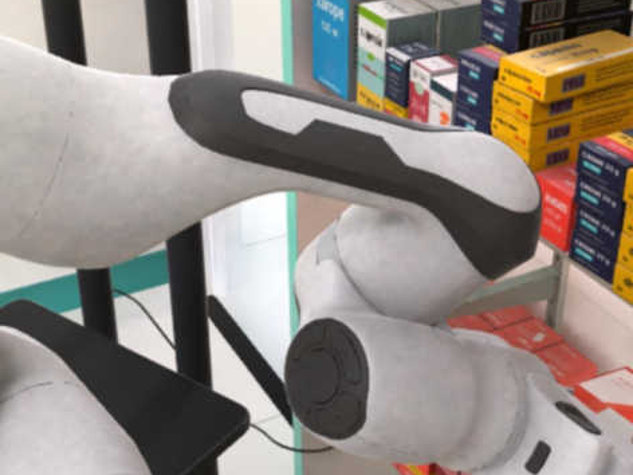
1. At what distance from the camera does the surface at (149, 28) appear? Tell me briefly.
The surface at (149, 28) is at a depth of 1213 mm.
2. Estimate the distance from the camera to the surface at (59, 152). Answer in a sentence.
From where the picture was taken, the surface at (59, 152) is about 511 mm away.
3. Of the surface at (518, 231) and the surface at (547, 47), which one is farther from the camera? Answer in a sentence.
Ranking the surface at (547, 47) and the surface at (518, 231) by depth, the farther comes out as the surface at (547, 47).
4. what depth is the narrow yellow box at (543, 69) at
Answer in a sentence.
The narrow yellow box at (543, 69) appears at a camera distance of 838 mm.
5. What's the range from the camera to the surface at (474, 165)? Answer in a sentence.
The range from the camera to the surface at (474, 165) is 616 mm.
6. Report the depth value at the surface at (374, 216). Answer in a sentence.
The distance between the lens and the surface at (374, 216) is 648 mm.
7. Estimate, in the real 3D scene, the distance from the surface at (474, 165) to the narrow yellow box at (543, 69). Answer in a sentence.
As the crow flies, the surface at (474, 165) to the narrow yellow box at (543, 69) is 257 mm.
